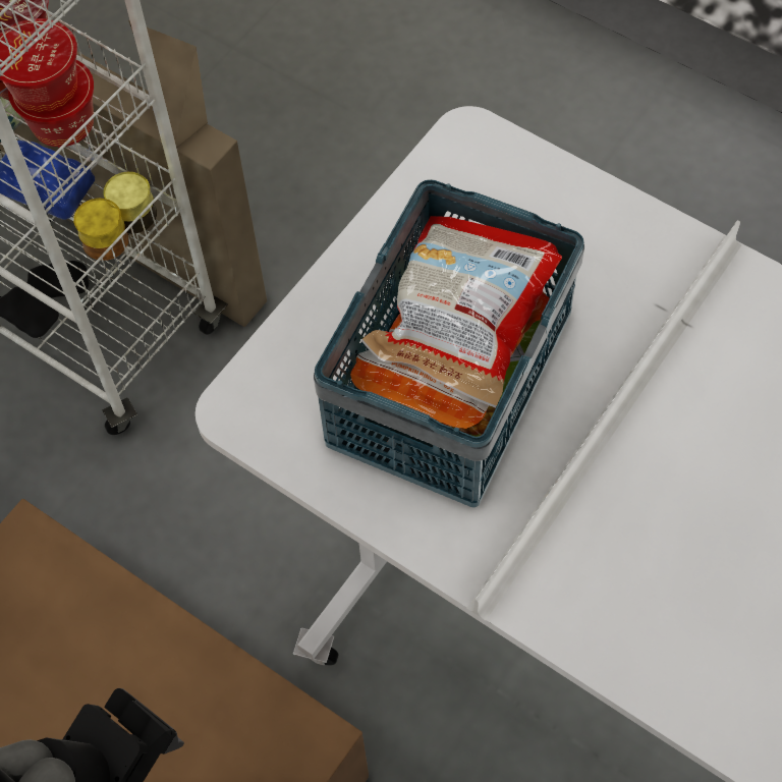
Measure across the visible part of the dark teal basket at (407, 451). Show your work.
Real size ≈ 33.8 cm
Opposite edges: (380, 470), (508, 203)
Size in pixels = sqrt((508 - 380)^2 + (470 - 203)^2) = 296 px
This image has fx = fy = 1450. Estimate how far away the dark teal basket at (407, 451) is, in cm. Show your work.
Distance from the camera = focal length * real size / size in pixels = 1450 * 33.8 / 296 = 165.6 cm
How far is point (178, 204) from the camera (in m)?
2.310
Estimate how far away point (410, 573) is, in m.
1.623
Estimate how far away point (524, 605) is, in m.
1.593
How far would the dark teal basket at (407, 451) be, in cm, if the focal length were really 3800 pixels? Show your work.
Distance from the camera = focal length * real size / size in pixels = 3800 * 33.8 / 296 = 433.9 cm
